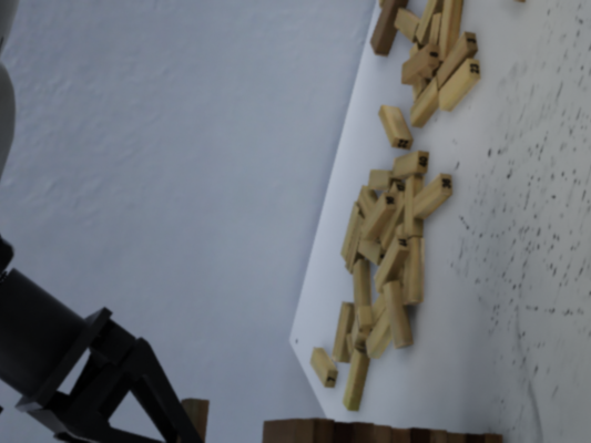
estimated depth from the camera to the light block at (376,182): 1.073 meters
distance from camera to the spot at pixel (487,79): 0.915 meters
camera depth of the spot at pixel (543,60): 0.836 meters
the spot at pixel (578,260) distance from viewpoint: 0.761 meters
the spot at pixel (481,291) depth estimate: 0.879 meters
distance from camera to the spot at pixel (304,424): 0.781 meters
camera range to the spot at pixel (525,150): 0.845 meters
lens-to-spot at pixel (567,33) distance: 0.811 meters
